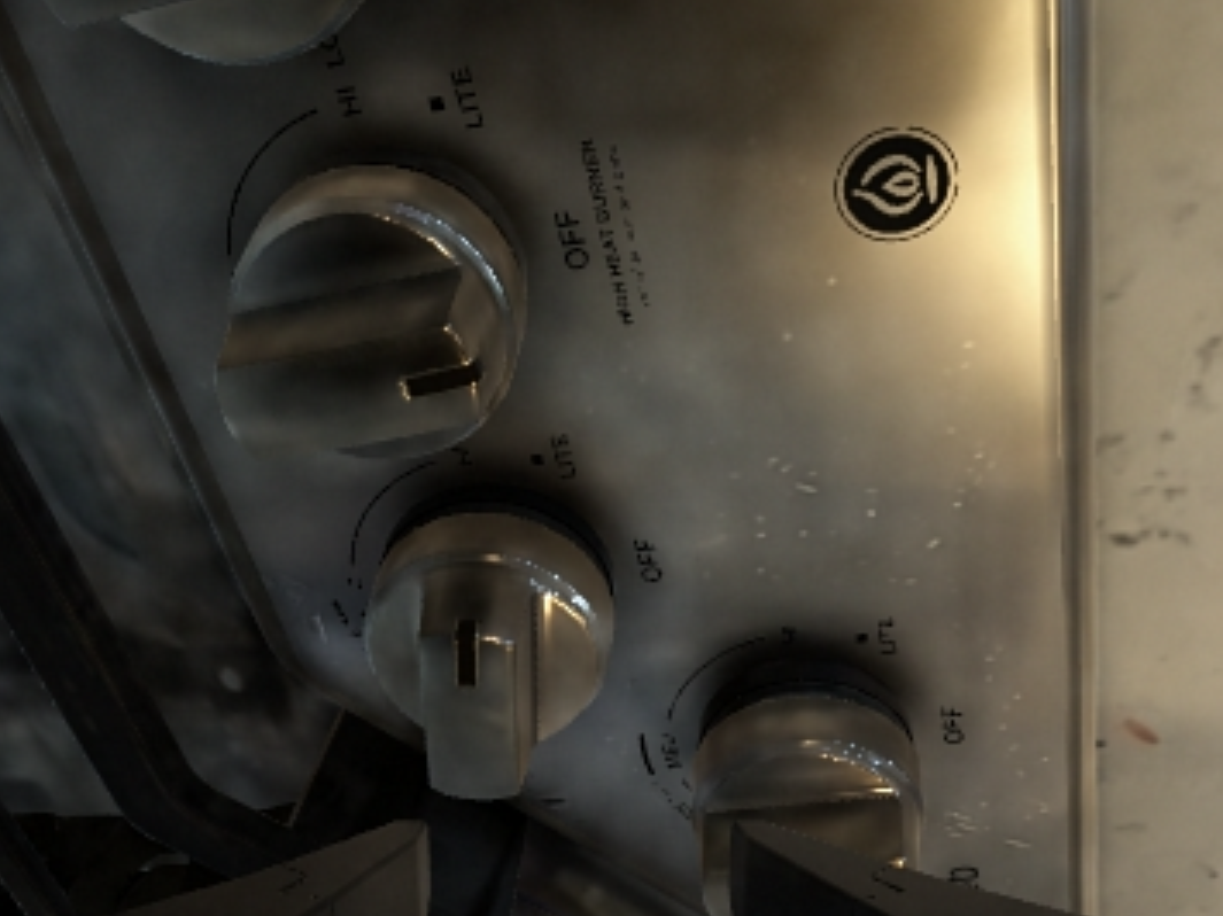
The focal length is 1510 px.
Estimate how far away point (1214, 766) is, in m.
0.295
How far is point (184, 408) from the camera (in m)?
0.257
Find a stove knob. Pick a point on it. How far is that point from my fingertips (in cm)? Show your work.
Where the fingertips would meet: pixel (579, 847), depth ≈ 19.5 cm
Stove knob: pixel (397, 325), depth ≈ 20.1 cm
Forward = object depth - fingertip depth = 20.1 - 19.5 = 0.6 cm
Right of the fingertips ≈ -2.4 cm
Down from the fingertips ≈ -6.9 cm
Straight-line distance = √(forward² + right² + down²) = √(0.6² + (-2.4)² + (-6.9)²) = 7.3 cm
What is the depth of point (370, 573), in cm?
27.7
